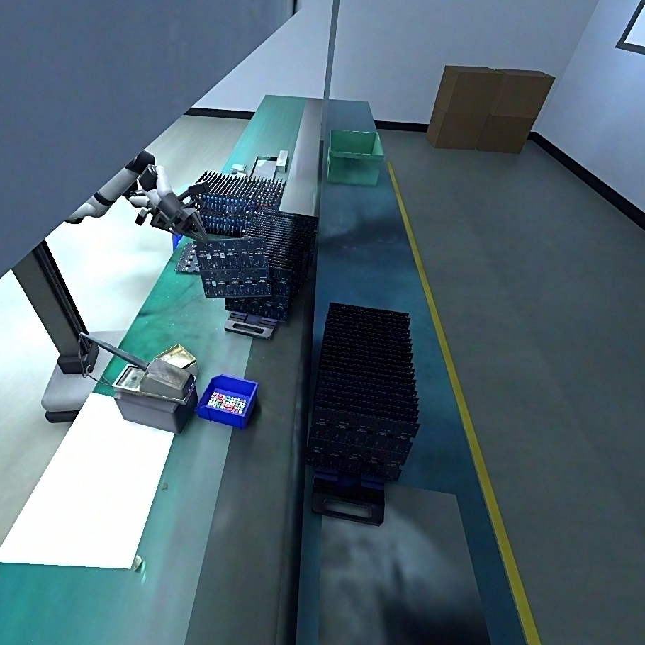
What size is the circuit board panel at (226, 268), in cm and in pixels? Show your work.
Actual size: about 20.0 cm
Edge pixels: (199, 270), (268, 266)
Size in the image = sqrt((268 - 199)^2 + (270 - 266)^2) = 69 px
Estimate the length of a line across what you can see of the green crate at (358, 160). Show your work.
Actual size: about 28.0 cm
Edge pixels: (328, 155), (383, 159)
Size in the image = sqrt((383 - 328)^2 + (159 - 155)^2) = 55 px
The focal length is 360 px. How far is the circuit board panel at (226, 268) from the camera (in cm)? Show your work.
Depth = focal length * actual size / size in the image = 360 * 20.0 / 69 = 104.3 cm
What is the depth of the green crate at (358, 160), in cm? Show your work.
Depth = focal length * actual size / size in the image = 360 * 28.0 / 55 = 183.3 cm
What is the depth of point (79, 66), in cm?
33.2
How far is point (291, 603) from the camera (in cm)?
63.6
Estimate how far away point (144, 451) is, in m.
0.825
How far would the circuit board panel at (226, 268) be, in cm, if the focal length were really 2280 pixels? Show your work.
Depth = focal length * actual size / size in the image = 2280 * 20.0 / 69 = 660.9 cm
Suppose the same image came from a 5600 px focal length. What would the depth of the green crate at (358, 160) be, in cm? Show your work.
Depth = focal length * actual size / size in the image = 5600 * 28.0 / 55 = 2850.9 cm
